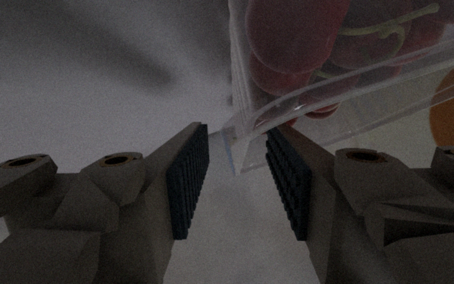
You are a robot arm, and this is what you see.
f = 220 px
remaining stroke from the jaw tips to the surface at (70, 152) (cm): 4.9
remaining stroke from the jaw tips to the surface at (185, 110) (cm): 5.3
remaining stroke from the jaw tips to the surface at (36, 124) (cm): 0.6
